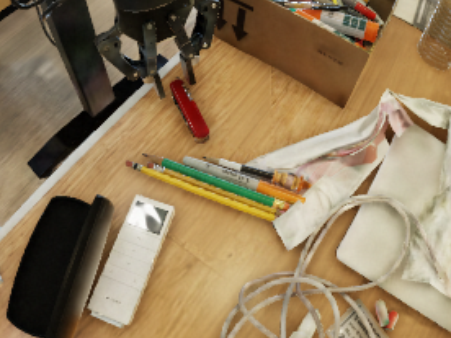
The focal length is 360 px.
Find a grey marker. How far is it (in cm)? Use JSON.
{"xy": [193, 162], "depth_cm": 39.4}
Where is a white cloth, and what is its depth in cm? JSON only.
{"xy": [442, 221], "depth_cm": 32.9}
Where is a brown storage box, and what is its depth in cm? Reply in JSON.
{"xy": [332, 75], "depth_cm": 41.0}
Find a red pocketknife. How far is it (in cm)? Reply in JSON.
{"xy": [201, 136], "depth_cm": 40.2}
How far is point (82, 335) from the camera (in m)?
0.306
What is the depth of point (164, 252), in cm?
35.2
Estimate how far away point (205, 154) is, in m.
0.411
